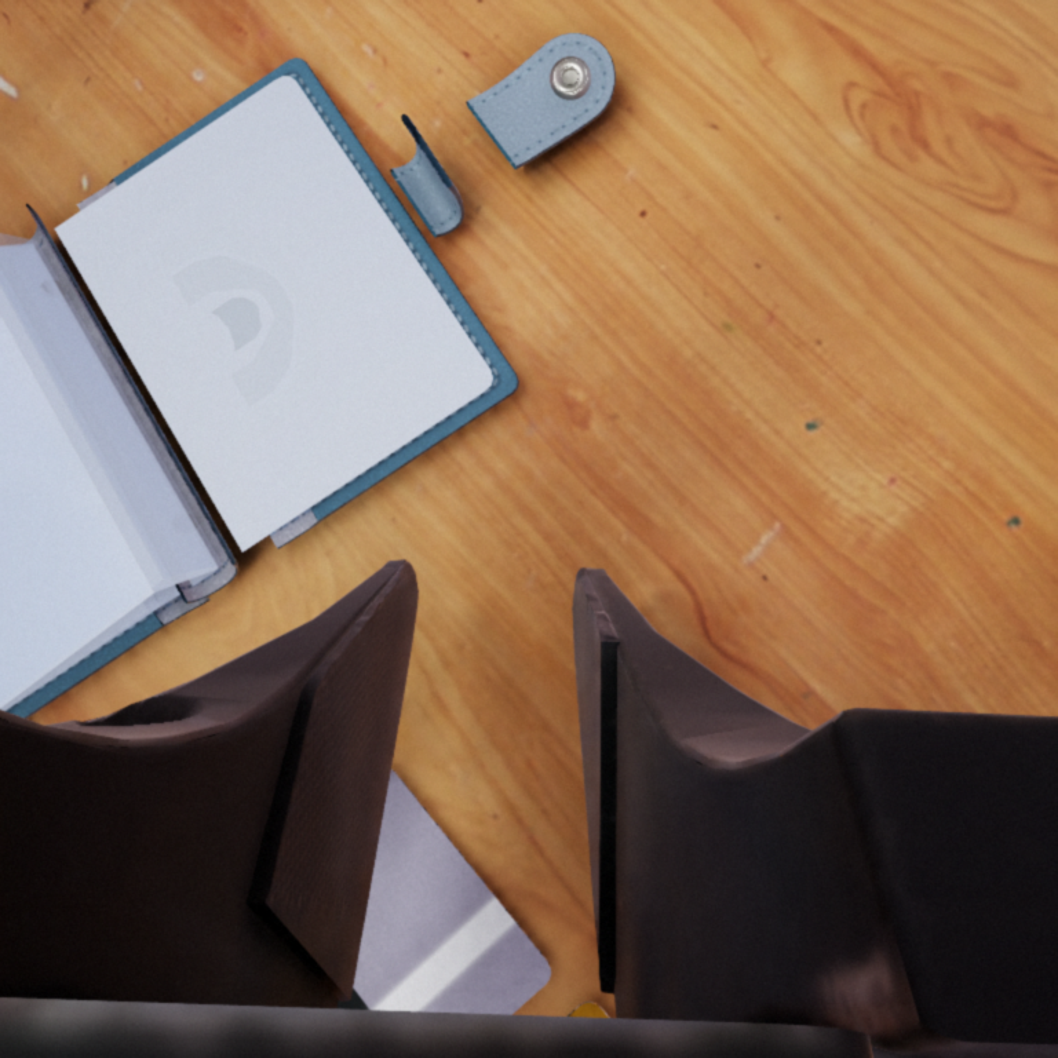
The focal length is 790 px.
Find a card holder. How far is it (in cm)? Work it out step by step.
Location: (291, 387)
Edges: (150, 394), (413, 219)
Span in pixels = sqrt((413 - 150)**2 + (394 - 219)**2) = 316 px
True span ~ 7.5 cm
Distance from the camera = focal length * true span / span in pixels = 790 * 7.5 / 316 = 18.8 cm
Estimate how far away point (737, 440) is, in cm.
17.7
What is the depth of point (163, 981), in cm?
5.9
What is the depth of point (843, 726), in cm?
3.5
